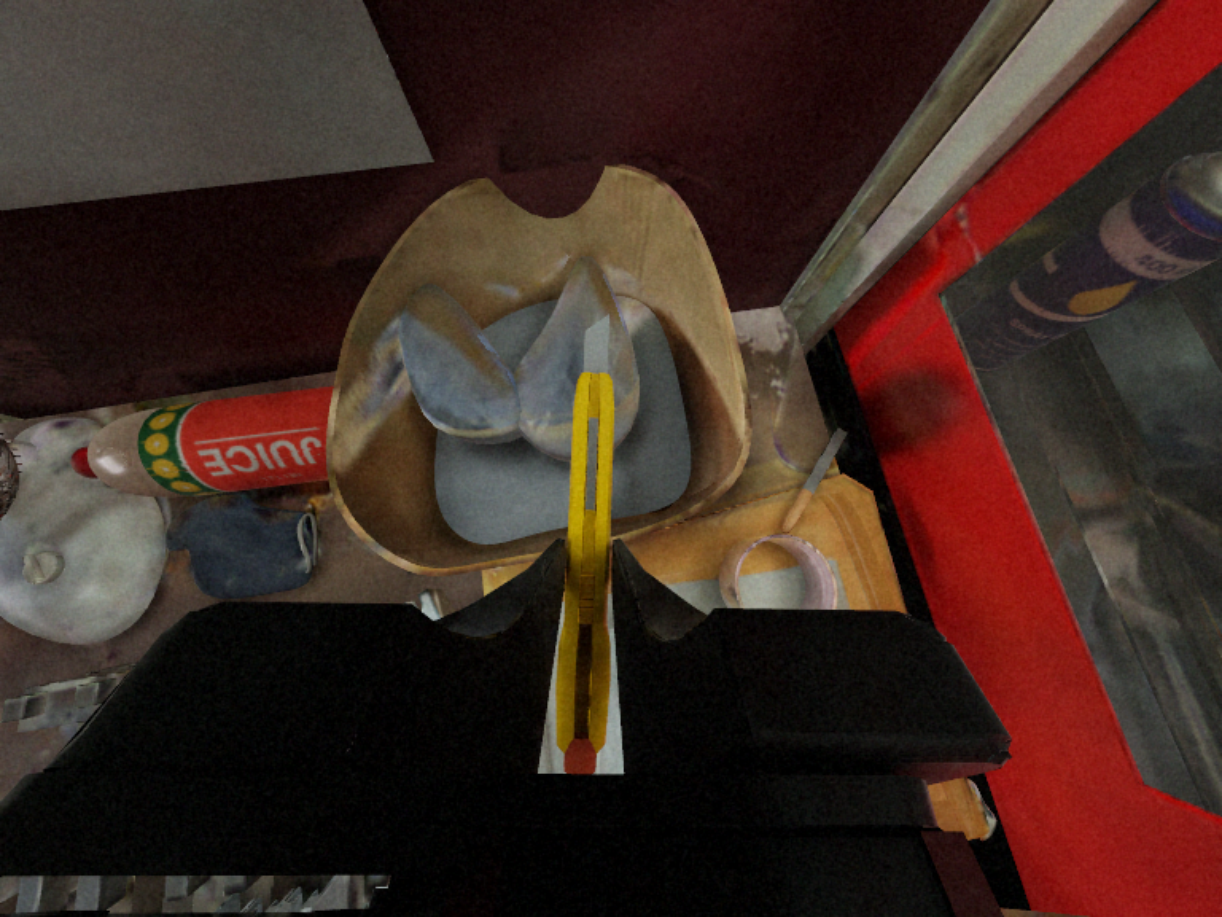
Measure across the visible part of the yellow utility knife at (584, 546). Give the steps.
True span ≈ 15.0 cm
Endpoints: (582, 732), (587, 329)
Span in pixels = √((587 − 582)² + (732 − 329)²) = 403 px
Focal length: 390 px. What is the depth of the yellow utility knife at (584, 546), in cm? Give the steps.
Distance = focal length × true span / span in pixels = 390 × 15.0 / 403 = 14.5 cm
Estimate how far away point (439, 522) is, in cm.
31.5
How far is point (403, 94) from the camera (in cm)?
20.5
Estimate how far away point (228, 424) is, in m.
0.328
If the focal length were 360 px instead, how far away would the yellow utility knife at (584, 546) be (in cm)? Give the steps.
Distance = focal length × true span / span in pixels = 360 × 15.0 / 403 = 13.4 cm
